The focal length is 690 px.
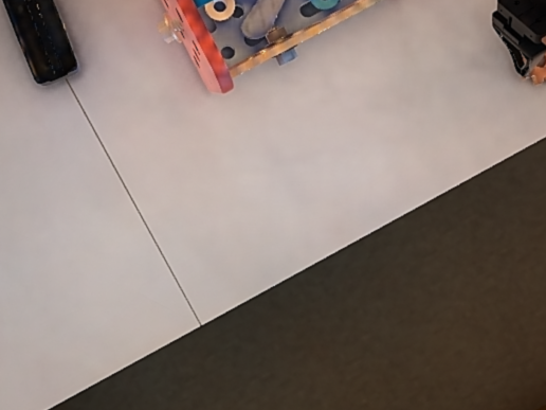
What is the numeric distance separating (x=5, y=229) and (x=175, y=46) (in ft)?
0.917

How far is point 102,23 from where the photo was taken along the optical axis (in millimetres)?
756

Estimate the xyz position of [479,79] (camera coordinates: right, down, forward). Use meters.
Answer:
(0.232, -0.141, 0.800)

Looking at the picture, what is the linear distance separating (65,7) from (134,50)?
91 millimetres

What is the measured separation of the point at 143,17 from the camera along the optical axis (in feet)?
2.494

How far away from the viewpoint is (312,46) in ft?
2.559

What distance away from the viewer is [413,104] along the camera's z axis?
2.600ft

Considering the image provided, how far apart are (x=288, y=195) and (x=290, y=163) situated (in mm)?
36

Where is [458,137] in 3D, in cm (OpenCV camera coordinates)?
(20.8, -7.7, 79.8)

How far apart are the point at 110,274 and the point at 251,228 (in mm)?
166

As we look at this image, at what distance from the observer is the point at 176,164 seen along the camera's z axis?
30.16 inches

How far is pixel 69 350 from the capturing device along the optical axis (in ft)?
2.481

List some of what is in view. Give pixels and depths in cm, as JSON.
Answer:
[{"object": "toy wrench", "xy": [271, 2], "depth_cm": 75.1}, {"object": "black plastic case", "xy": [48, 37], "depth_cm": 74.7}]

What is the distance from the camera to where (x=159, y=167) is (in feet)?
2.507

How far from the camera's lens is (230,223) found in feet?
2.536
